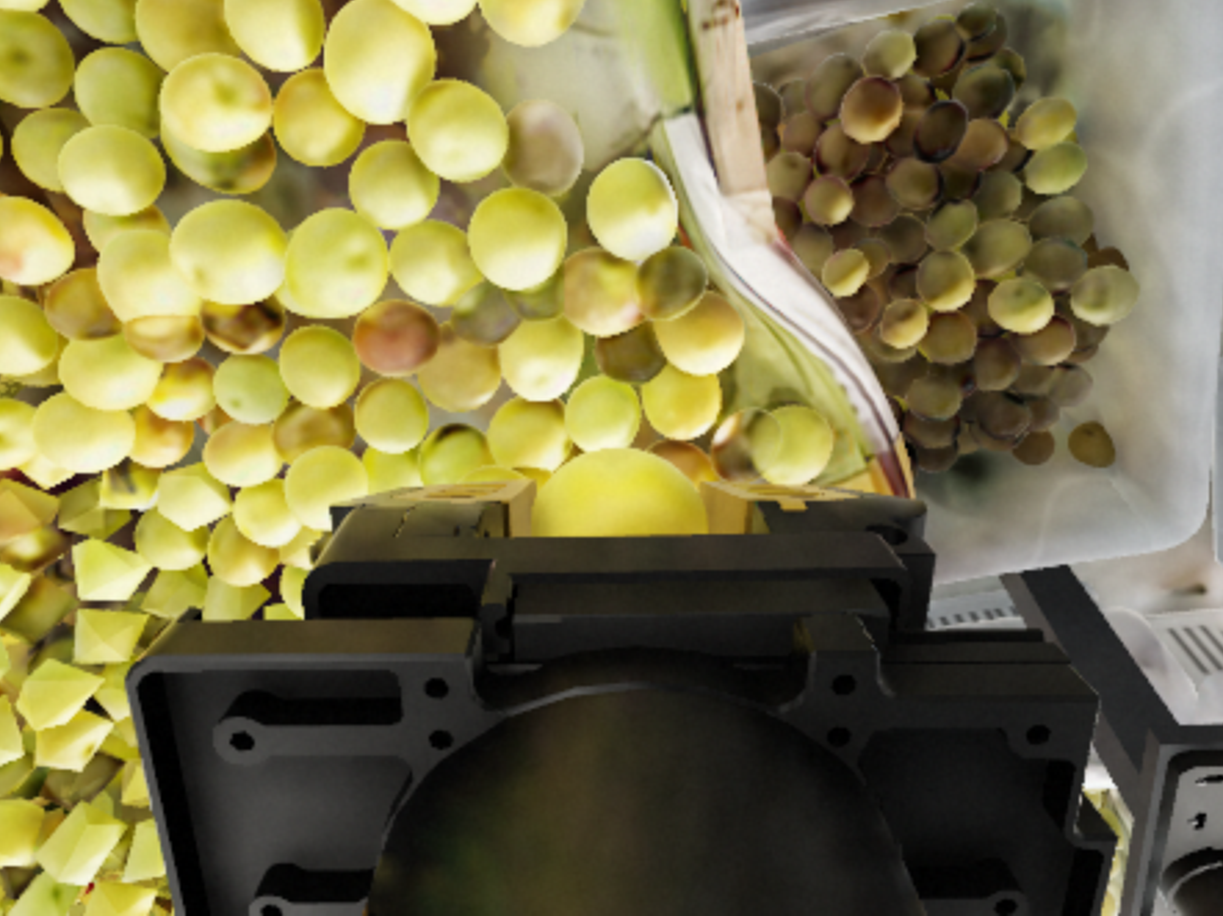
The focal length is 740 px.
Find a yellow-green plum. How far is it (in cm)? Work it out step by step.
Location: (529, 244)
Edge pixels: (517, 188), (517, 289)
Apparent size = 289 − 188 = 101 px
Real size ≈ 3.9 cm
Distance = focal length × real size ÷ apparent size = 740 × 3.9 ÷ 101 = 28.6 cm
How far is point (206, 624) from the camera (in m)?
0.077
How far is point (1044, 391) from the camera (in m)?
0.546
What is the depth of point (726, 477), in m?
0.317
